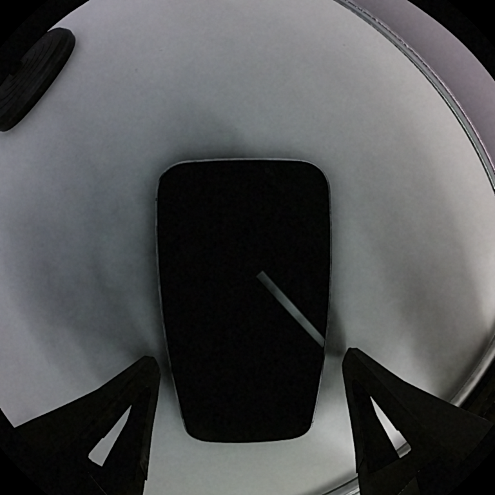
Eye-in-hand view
Input: The surface at (x=372, y=151) sits on which side of the fingers, left or right?
Output: right
Input: What is the two-direction offset between the gripper axis and the surface at (x=176, y=189)? [cm] Positive means right and down.
Output: (-2.9, -7.7)
Input: Which side of the fingers is the surface at (x=233, y=100) on, and how far over? [cm] Use signs: + is right.
Output: -0.8
Input: gripper pushed 5.6 centimetres where it points... still short of the surface at (x=372, y=151)?
Output: No.
